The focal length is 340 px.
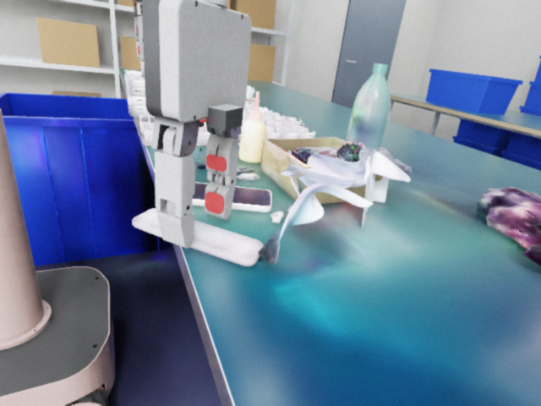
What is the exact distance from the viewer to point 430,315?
1.239 ft

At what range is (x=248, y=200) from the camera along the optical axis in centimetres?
58.6

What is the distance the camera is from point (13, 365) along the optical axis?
859mm

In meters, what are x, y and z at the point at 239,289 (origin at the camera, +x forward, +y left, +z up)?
(0.385, 0.035, -0.099)

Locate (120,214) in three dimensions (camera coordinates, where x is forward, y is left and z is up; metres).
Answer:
(1.639, 0.720, -0.055)

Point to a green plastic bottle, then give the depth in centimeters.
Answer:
(369,127), 75.3 centimeters

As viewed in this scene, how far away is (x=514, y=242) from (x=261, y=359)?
1.700ft

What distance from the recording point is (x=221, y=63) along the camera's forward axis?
1.240 feet

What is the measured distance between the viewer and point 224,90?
15.65 inches

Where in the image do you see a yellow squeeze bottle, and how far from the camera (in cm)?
(256, 134), 78.6 cm

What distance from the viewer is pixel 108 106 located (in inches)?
74.33

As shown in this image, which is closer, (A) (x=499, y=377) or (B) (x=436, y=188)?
(A) (x=499, y=377)

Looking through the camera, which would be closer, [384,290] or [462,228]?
[384,290]

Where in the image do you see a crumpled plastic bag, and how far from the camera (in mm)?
(324, 177), 518 mm

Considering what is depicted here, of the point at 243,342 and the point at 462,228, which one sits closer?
the point at 243,342

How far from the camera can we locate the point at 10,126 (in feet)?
4.34

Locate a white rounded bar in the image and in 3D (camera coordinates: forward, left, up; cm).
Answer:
(238,244), at (45.1, 4.2, -5.6)

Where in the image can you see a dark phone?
(248,194)

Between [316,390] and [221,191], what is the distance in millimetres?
289

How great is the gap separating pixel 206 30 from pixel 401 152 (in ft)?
2.97

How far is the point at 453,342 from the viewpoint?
0.34 m

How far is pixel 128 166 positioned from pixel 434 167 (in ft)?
4.19
